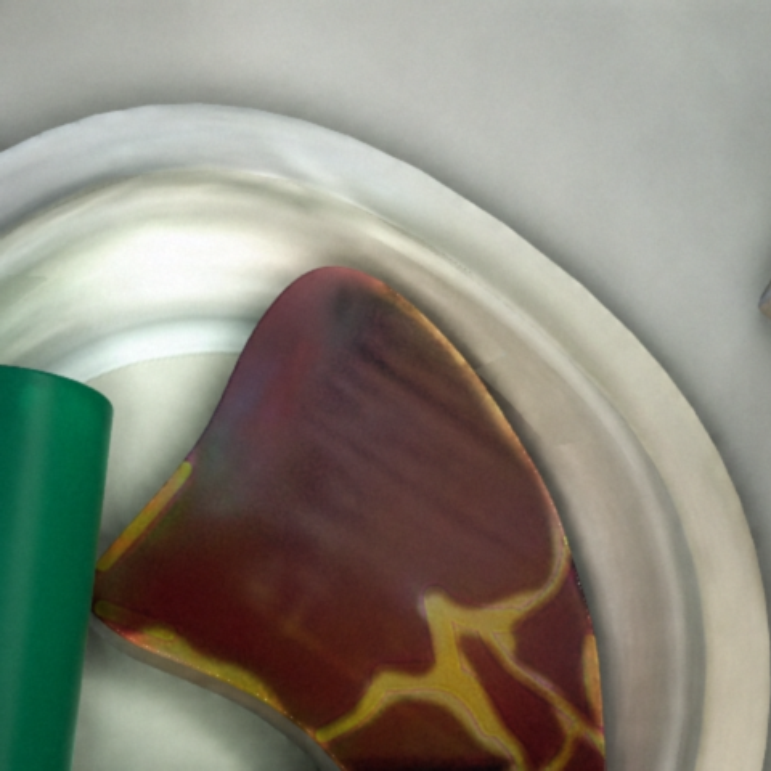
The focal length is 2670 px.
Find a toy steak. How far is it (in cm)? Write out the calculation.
Pixel: (317, 495)
Edge pixels: (202, 433), (602, 703)
Apparent size = √((602 - 202)² + (703 - 433)²) = 483 px
True size ≈ 6.9 cm
Distance from the camera = focal length · true size / apparent size = 2670 · 6.9 / 483 = 38.1 cm
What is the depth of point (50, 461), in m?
0.357
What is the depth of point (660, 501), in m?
0.397
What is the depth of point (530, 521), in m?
0.388
